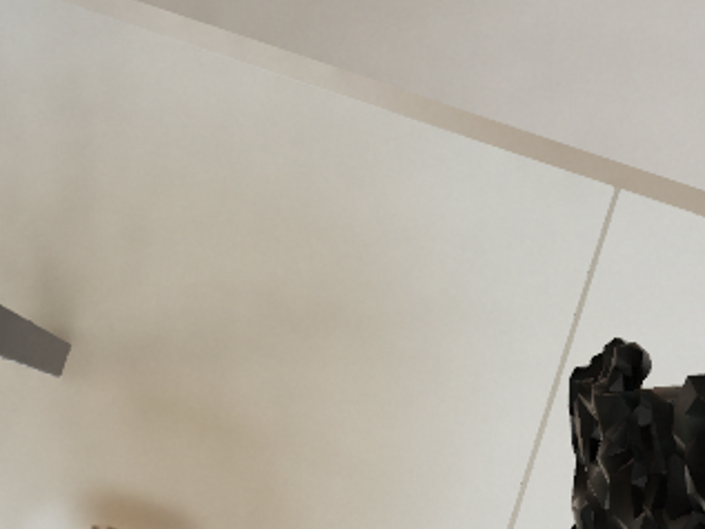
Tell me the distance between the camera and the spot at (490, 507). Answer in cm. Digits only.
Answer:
91.5
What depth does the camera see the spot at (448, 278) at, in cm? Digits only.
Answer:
92.8
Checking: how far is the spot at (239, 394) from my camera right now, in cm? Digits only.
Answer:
91.5
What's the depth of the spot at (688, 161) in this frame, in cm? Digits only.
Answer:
88.0
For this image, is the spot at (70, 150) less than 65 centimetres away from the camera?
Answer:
no
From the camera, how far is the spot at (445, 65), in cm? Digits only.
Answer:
88.0
